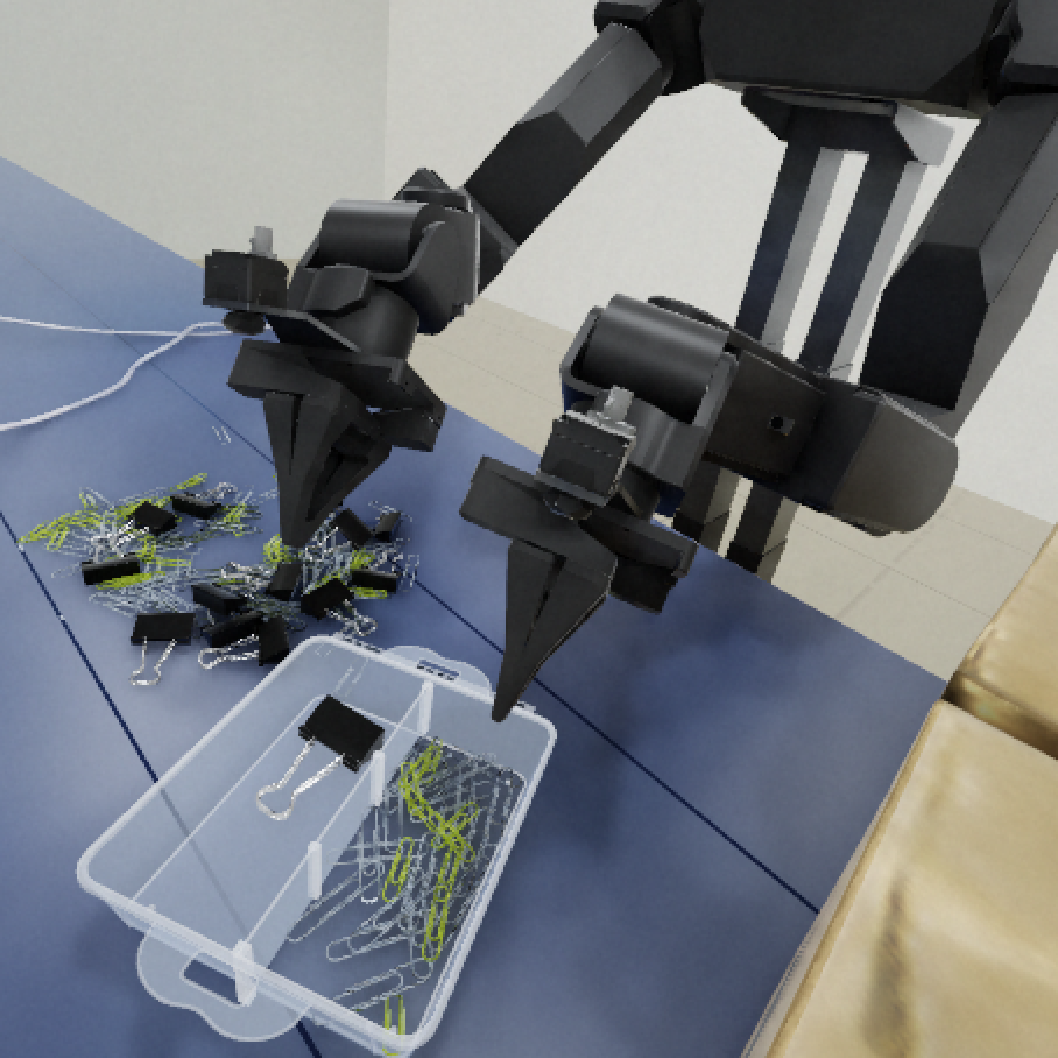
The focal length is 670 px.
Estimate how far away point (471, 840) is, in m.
0.321
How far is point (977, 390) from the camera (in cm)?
53.4
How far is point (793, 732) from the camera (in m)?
0.421
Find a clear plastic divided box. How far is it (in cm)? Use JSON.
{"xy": [189, 900], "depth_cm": 28.0}
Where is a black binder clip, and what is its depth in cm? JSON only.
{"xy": [350, 739], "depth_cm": 34.8}
